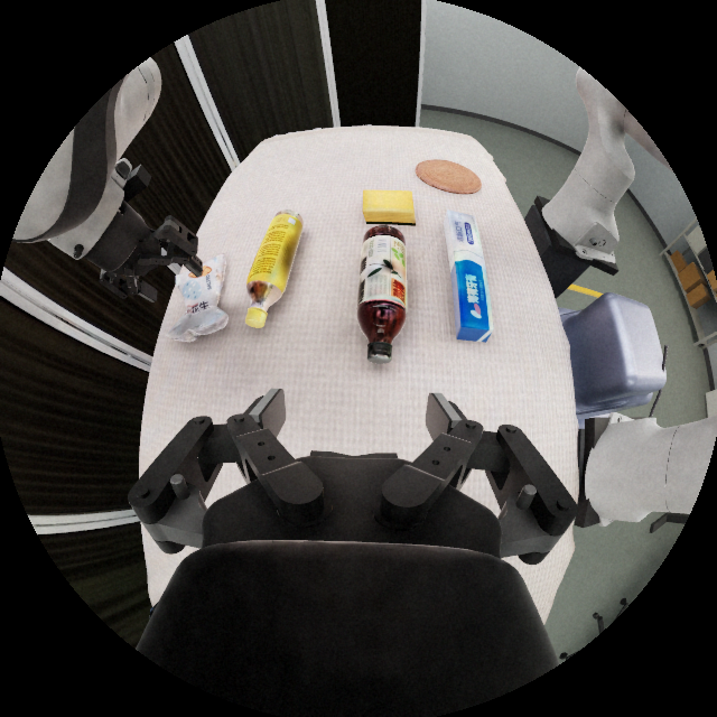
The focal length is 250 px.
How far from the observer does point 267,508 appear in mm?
56

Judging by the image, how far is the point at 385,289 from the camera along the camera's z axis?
0.28 m

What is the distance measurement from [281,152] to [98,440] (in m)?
1.00

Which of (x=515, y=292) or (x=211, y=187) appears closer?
(x=515, y=292)

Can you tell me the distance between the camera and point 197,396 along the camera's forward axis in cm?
32.1

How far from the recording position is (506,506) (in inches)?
2.41

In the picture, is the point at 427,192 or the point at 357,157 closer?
the point at 427,192

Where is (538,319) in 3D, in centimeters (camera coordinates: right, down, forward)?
(28.5, -6.1, 32.7)

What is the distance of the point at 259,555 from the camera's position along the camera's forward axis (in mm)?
22

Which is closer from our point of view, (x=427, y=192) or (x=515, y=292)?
(x=515, y=292)

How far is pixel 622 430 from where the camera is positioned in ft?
0.68

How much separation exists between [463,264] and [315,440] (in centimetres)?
30.8

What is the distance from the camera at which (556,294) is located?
0.51m

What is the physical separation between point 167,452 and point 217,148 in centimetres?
140.1

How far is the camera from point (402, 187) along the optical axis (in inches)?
17.01

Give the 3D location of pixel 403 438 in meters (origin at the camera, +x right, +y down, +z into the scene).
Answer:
(0.055, 0.096, 0.290)

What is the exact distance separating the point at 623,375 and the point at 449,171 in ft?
1.83
